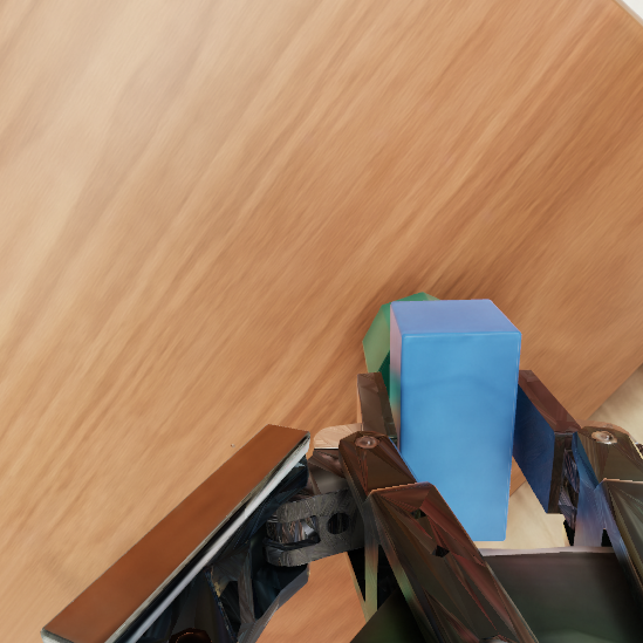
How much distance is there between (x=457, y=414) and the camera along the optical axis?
0.478 feet

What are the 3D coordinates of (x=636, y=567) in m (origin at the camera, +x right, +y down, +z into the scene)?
(0.043, 0.034, 0.081)

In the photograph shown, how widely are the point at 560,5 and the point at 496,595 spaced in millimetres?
178

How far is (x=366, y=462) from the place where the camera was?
0.11 meters

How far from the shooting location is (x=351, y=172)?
0.641 feet

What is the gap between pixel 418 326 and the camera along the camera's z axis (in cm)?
14.5

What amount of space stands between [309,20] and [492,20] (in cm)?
5.8

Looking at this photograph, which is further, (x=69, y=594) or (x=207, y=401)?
(x=69, y=594)

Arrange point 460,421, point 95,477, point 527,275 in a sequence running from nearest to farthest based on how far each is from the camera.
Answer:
point 460,421 < point 527,275 < point 95,477

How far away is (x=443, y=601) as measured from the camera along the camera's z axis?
75 millimetres

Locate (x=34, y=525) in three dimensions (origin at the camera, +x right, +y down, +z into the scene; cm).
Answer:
(-11.8, 8.3, 23.9)

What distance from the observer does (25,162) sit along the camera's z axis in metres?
0.20

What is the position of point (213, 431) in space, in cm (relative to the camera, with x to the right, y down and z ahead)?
(-4.2, 4.3, 22.6)

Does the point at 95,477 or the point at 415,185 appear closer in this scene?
the point at 415,185

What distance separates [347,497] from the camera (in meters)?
0.12

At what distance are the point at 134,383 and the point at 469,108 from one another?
0.510 feet

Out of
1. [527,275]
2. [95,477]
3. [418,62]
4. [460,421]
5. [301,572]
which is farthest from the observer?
[95,477]

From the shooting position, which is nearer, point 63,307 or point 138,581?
point 138,581

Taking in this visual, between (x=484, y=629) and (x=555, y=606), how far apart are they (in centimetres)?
1.8

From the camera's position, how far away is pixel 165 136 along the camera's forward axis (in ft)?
0.63

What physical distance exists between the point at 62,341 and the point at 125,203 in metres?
0.06

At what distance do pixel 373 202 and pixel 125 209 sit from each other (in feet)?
0.28

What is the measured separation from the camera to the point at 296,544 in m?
0.12
